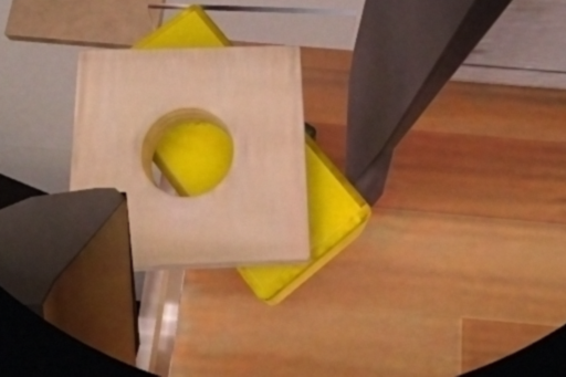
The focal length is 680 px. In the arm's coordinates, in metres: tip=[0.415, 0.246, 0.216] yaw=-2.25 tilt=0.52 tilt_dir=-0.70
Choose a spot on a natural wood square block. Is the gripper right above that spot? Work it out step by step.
Natural wood square block: pixel (264, 101)
Spot straight below the gripper: (323, 308)
Offset right in the image ≈ -0.013 m
Offset up in the image ≈ 0.036 m
Image right, in the arm's axes = (cos(yaw), sin(yaw)) = (cos(-2.25), sin(-2.25)) = (-0.628, -0.778)
Image up, in the arm's axes = (-sin(yaw), cos(yaw)) = (0.778, -0.628)
Move = offset right × image right + offset up × image up = -0.013 × (-0.628, -0.778) + 0.036 × (0.778, -0.628) = (0.036, -0.012) m
New position = tip + move = (0.415, 0.246) + (0.036, -0.012) = (0.451, 0.234) m
Distance to move = √(0.036² + (-0.012)²) = 0.038 m
Lined up (within 0.02 m)? 0.038 ≥ 0.02, so no
